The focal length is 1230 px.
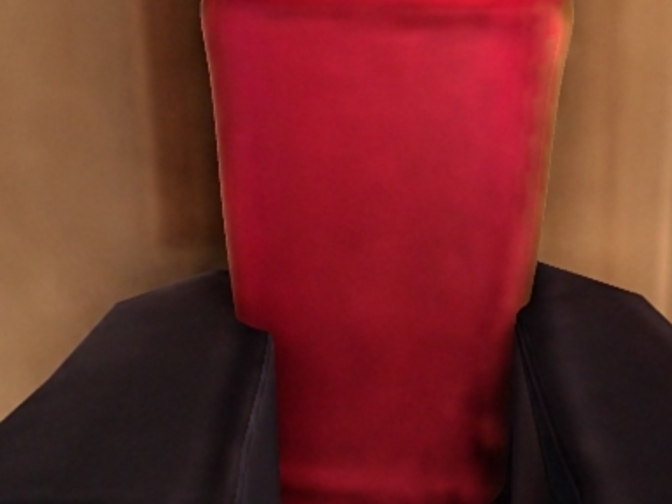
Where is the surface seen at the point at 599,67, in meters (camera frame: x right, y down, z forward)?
(0.022, -0.015, 0.101)

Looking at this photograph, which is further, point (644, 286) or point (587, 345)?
point (644, 286)

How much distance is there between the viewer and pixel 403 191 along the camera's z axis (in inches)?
3.10

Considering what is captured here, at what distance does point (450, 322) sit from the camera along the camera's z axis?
82mm

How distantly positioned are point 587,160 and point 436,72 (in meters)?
0.032

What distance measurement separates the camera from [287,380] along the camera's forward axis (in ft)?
0.281

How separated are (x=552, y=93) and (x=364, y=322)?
0.064ft

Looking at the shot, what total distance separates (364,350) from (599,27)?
3.6 cm

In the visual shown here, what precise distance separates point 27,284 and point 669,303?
57mm

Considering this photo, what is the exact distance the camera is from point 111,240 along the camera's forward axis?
108 mm

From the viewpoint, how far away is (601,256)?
0.107m

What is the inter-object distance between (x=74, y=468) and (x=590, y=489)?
0.028 m

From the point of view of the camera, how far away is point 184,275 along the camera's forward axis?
0.109 meters

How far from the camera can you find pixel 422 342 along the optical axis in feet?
0.272

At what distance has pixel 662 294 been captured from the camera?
108mm

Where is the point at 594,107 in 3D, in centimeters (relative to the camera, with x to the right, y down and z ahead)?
(2.2, -1.2, 10.2)

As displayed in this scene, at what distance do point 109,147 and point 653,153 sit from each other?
4.6 cm

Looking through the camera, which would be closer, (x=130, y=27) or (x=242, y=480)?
(x=242, y=480)

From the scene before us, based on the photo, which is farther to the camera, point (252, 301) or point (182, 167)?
point (182, 167)

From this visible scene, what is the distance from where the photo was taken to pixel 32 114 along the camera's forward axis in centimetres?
10.4

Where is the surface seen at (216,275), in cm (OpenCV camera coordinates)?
(-0.9, 0.2, 9.3)
